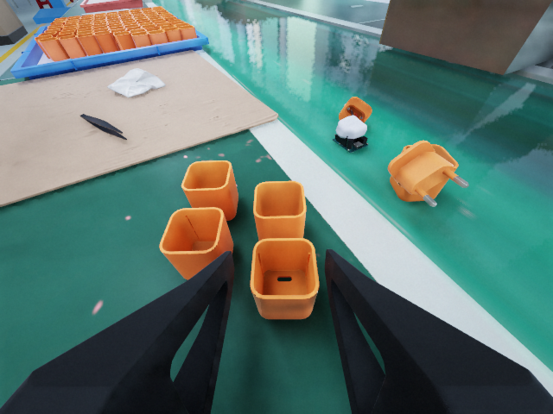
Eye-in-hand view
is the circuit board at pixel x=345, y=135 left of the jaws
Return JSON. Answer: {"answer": false}
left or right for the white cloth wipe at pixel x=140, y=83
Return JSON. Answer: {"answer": "left"}
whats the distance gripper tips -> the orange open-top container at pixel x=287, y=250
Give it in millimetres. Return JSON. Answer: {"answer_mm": 11}
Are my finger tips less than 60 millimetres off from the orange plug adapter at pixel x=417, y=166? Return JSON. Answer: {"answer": false}
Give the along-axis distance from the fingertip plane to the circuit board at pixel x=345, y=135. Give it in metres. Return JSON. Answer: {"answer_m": 0.149}
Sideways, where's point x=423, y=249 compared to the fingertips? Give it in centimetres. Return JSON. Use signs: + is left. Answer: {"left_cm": -10.3}
